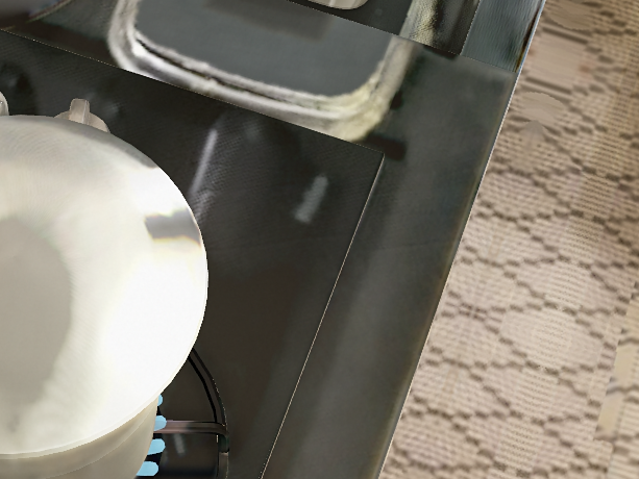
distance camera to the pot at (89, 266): 66.9cm
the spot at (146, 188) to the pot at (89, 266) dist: 4.7cm
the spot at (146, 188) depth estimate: 69.7cm
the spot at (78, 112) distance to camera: 91.2cm
